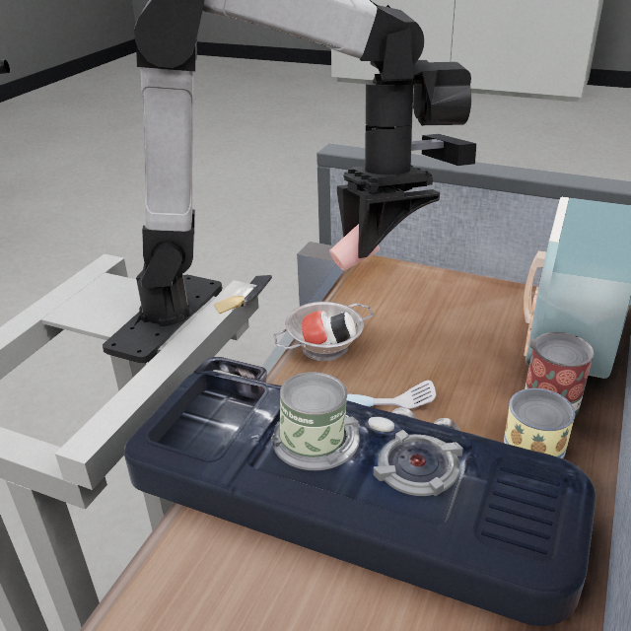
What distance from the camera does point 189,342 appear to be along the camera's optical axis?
89.6 centimetres

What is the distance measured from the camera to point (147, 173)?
816 millimetres

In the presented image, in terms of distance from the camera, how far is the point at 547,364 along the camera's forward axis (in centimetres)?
72.4

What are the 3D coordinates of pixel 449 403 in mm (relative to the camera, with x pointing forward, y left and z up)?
(785, -153, -101)

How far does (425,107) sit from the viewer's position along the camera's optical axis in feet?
2.682

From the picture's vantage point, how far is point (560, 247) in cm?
77.1

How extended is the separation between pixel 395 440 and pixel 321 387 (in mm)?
89

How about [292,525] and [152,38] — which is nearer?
[292,525]

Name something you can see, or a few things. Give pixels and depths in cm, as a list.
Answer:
- dark blue toy stove (355, 512): 60.1 cm
- pink cup (343, 254): 85.9 cm
- silver metal colander (290, 326): 86.7 cm

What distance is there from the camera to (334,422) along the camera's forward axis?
637mm

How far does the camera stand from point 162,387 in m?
0.829

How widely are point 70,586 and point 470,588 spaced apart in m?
0.582

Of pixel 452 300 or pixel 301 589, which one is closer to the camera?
pixel 301 589

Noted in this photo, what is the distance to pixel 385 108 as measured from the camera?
0.801 meters

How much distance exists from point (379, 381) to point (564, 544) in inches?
12.13

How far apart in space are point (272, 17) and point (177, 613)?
0.595 meters

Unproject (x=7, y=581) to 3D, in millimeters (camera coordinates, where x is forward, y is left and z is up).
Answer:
(996, 447, -386)

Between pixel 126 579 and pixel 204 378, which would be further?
pixel 204 378
